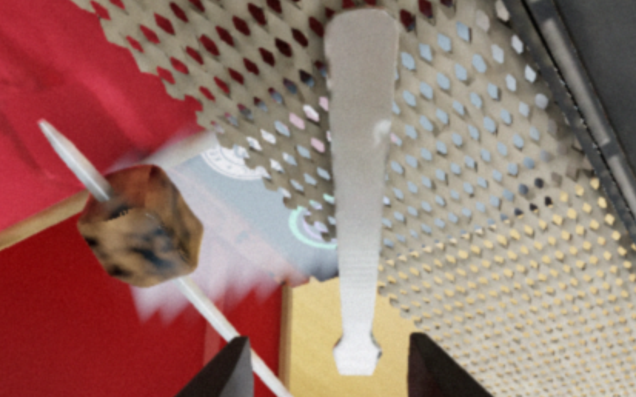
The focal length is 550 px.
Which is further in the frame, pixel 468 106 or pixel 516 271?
pixel 516 271

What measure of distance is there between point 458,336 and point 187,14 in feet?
0.370

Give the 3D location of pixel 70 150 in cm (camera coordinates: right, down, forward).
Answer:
(-4.1, -0.8, 9.1)

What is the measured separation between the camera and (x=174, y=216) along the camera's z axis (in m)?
0.104

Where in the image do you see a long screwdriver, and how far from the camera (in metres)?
(145, 237), 0.100 metres

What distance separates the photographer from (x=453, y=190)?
0.351 feet

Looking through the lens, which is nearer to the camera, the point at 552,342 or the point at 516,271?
the point at 516,271

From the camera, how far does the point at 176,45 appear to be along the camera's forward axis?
8.3 centimetres

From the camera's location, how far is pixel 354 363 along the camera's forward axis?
0.160 meters

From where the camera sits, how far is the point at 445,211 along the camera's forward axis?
0.366 ft

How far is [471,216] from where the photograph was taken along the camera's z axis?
11.3cm

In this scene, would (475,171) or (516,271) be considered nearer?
(475,171)

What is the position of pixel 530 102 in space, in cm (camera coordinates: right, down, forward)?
(3.5, -1.6, 9.1)

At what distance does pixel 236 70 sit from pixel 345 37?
19 mm

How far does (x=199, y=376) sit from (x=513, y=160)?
0.217 ft

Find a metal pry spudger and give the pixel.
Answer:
(370, 66)

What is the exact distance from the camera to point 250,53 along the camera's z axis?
0.274ft

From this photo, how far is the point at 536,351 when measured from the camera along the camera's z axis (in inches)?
6.25

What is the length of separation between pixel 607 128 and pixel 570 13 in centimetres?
2.2
